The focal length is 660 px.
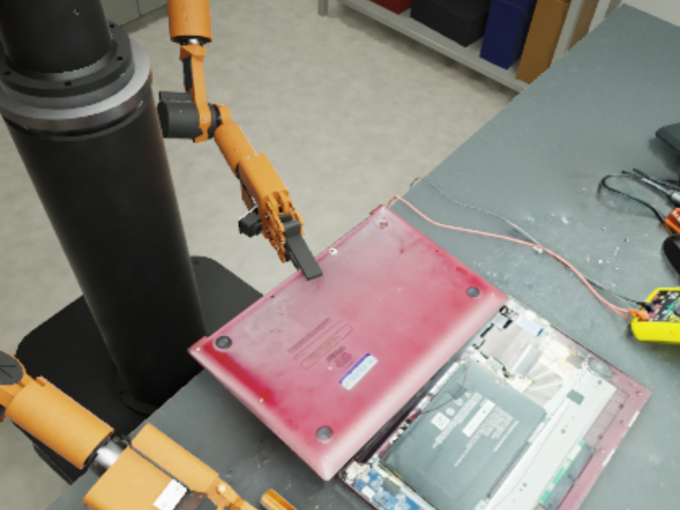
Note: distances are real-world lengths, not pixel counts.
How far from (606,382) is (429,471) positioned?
0.869ft

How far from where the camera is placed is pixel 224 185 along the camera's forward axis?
81.95 inches

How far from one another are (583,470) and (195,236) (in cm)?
143.1

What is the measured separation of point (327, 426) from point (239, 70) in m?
1.99

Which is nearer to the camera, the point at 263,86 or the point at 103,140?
the point at 103,140

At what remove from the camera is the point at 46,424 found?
0.58 metres

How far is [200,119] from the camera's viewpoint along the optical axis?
98.3 cm

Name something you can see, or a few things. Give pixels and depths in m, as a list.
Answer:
- red laptop bottom cover (408, 289): 0.834 m

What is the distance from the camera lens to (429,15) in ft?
8.17

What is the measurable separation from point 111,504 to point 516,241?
0.65 m

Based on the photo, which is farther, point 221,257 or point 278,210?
point 221,257

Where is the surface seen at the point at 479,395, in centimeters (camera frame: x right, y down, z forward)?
(16.9, 17.0, 77.7)

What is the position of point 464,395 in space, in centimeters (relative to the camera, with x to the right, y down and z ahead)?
(15.1, 16.9, 77.7)

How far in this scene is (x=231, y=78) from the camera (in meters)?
2.44

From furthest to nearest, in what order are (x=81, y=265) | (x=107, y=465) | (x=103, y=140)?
(x=81, y=265)
(x=103, y=140)
(x=107, y=465)

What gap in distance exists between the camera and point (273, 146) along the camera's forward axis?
221.1 cm

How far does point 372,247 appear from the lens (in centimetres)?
87.4

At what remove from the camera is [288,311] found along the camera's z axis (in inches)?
31.52
